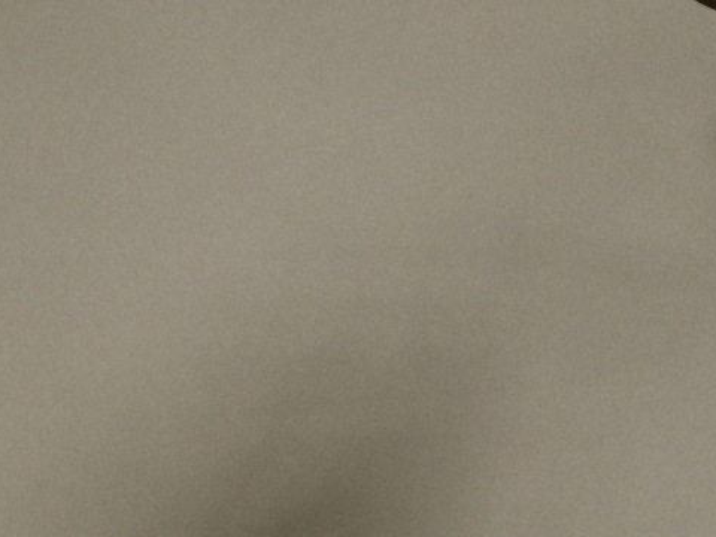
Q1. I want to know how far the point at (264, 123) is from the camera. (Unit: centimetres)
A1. Looking through the camera, the point at (264, 123) is about 31.0cm away.

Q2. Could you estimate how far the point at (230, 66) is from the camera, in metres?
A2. The estimated depth of the point at (230, 66) from the camera is 0.325m.

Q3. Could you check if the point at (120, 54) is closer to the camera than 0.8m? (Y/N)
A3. Y

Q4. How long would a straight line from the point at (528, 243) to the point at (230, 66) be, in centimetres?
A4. The actual distance between the point at (528, 243) and the point at (230, 66) is close to 17.4cm.

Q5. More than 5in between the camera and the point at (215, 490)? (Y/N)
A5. Y

